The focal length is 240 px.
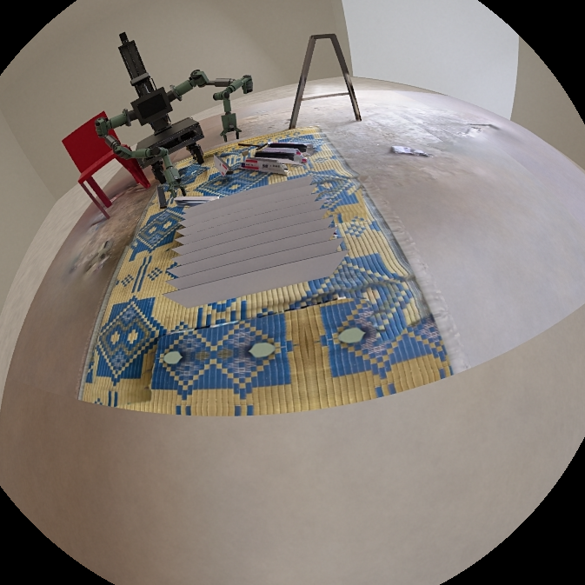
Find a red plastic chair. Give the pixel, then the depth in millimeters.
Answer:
[88,148], 1206 millimeters

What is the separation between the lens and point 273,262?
0.839 metres

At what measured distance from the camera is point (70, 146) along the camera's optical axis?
1.070 m

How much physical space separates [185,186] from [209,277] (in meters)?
0.835

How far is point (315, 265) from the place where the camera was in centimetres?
79.8

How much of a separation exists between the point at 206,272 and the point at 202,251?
126 mm

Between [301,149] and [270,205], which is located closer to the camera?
[270,205]

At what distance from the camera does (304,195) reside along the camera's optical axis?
104.2 centimetres

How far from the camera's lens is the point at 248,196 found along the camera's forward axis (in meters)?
1.071

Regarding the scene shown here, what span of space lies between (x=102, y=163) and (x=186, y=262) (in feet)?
4.308

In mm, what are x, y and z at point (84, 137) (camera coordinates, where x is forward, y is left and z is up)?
(1128, 1734, 1290)

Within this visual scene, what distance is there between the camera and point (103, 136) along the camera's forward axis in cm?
105.9

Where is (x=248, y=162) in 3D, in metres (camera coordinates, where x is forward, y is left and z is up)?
(1.370, 0.281, 0.844)

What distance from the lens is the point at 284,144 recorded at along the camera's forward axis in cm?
141.1

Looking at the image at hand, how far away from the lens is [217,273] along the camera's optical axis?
839mm

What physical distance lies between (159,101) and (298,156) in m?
1.153

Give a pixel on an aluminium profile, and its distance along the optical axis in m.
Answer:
[260,165], 1.330 m

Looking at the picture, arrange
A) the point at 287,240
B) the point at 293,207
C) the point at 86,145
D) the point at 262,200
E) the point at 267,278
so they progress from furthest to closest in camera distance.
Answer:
the point at 86,145, the point at 262,200, the point at 293,207, the point at 287,240, the point at 267,278

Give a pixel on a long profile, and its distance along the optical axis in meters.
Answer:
(268, 282), 0.814 meters

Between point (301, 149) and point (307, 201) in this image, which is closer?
point (307, 201)
